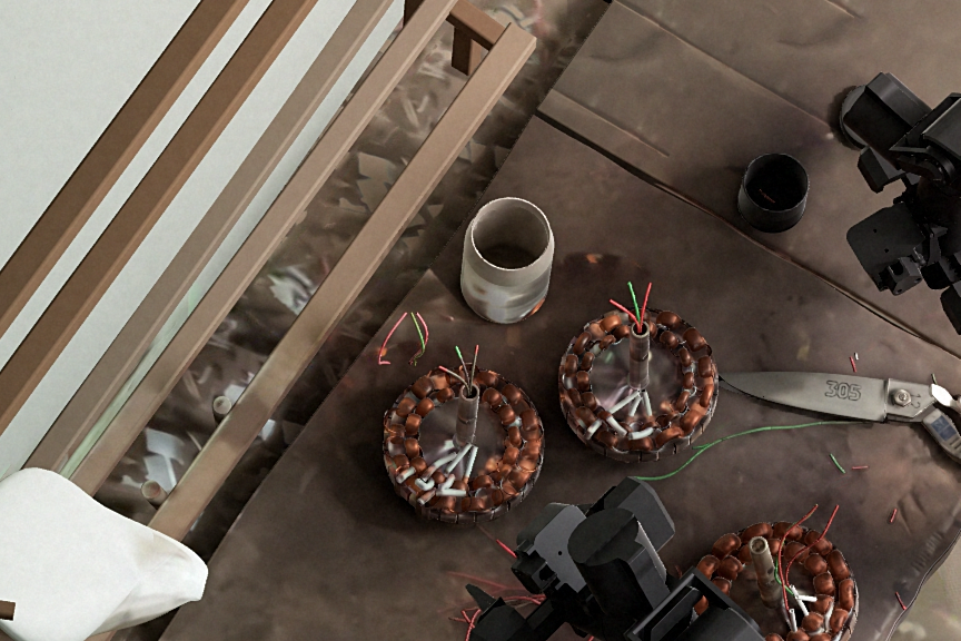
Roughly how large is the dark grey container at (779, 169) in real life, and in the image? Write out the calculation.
Actual size ~ 7.2 cm
Opposite edges: (763, 232), (784, 153)
Apparent size = sqrt((784 - 763)**2 + (232 - 153)**2) = 82 px
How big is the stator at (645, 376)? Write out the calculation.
Actual size ~ 14.3 cm
Opposite edges: (581, 440), (695, 327)
Apparent size = sqrt((695 - 581)**2 + (440 - 327)**2) = 161 px
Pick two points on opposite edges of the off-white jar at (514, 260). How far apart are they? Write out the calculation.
Actual size ~ 7.6 cm
Opposite edges: (462, 255), (551, 265)
Apparent size = sqrt((551 - 462)**2 + (265 - 255)**2) = 90 px
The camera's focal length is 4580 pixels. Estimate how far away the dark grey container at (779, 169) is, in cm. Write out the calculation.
Distance from the camera = focal length * actual size / apparent size = 4580 * 7.2 / 82 = 402.1 cm
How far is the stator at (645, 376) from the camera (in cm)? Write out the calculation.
Distance from the camera = focal length * actual size / apparent size = 4580 * 14.3 / 161 = 406.8 cm
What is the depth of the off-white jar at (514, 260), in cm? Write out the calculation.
Distance from the camera = focal length * actual size / apparent size = 4580 * 7.6 / 90 = 386.8 cm
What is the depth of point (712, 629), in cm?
338.6
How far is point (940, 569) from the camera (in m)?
4.821
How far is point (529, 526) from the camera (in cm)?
348.2
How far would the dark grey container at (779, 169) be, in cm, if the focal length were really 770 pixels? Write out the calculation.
Distance from the camera = focal length * actual size / apparent size = 770 * 7.2 / 82 = 67.6 cm
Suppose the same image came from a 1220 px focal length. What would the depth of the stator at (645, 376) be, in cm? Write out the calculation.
Distance from the camera = focal length * actual size / apparent size = 1220 * 14.3 / 161 = 108.4 cm
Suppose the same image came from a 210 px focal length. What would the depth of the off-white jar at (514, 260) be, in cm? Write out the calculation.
Distance from the camera = focal length * actual size / apparent size = 210 * 7.6 / 90 = 17.7 cm
